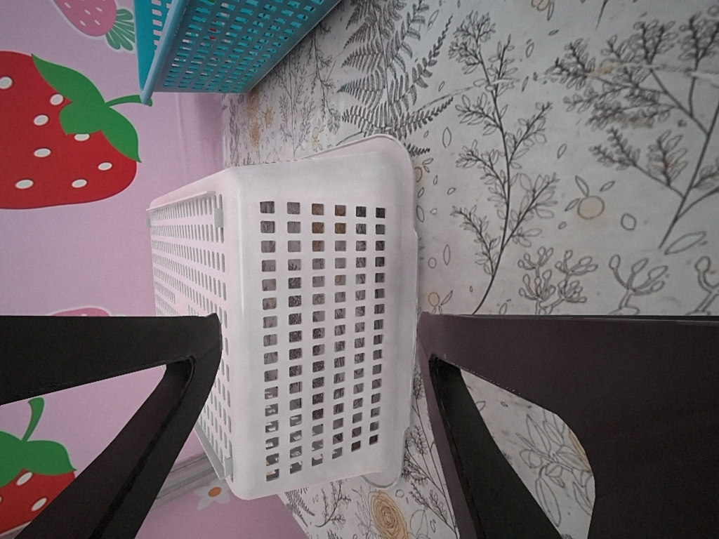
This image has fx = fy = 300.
In this photo, of the teal plastic basket at <255, 28> and the white plastic basket at <203, 278>, the one closer to the camera is the white plastic basket.
From where the picture was taken, pixel <548, 228> is about 5.4 inches away.
The depth of pixel <15, 415> is 14.2 inches.
Pixel <22, 83> is at a depth of 13.5 inches.
The offset in depth of pixel <241, 109> relative to pixel <253, 495> is 8.3 inches.
The depth of pixel <425, 425> is 7.7 inches.
The camera's distance to pixel <552, 145> comes out to 5.2 inches.
As the crow flies, the white plastic basket at <203, 278> to the teal plastic basket at <255, 28> is 8.0 inches.
